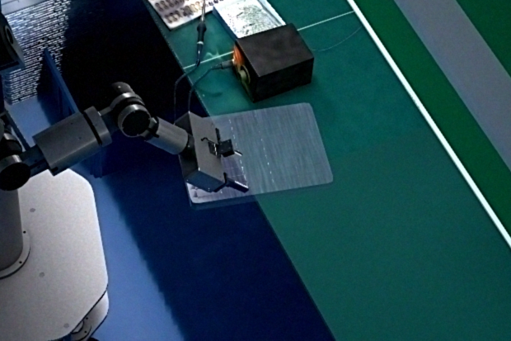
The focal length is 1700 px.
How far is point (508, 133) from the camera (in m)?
2.794
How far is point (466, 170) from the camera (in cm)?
394.3
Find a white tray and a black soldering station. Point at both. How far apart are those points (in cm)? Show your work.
White tray: at (234, 2), depth ≈ 425.0 cm
Black soldering station: at (272, 75), depth ≈ 400.6 cm
Offset across the image ≈ 20.0 cm
Depth offset = 425.0 - 400.6 = 24.4 cm
Distance = √(offset across the image² + depth offset²) = √(20.0² + 24.4²) = 31.5 cm
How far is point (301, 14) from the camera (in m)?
4.239
